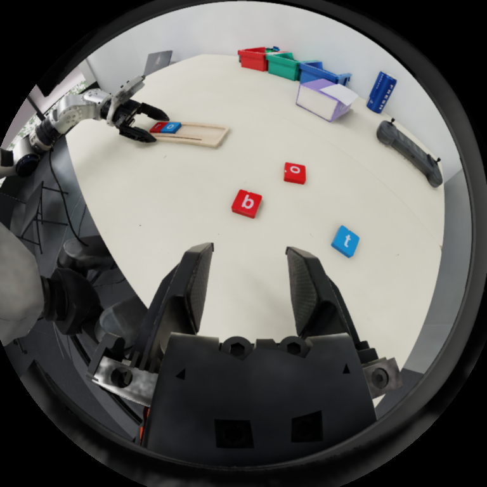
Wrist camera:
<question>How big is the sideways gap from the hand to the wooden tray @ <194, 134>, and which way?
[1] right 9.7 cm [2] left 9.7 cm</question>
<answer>2</answer>
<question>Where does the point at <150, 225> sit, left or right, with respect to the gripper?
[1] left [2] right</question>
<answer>1</answer>
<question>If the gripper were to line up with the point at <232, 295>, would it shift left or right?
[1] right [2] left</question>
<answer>2</answer>
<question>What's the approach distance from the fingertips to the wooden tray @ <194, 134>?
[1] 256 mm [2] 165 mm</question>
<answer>1</answer>
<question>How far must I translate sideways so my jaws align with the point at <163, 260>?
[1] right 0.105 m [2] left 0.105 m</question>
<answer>2</answer>
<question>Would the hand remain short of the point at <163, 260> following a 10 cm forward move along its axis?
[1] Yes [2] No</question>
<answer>2</answer>
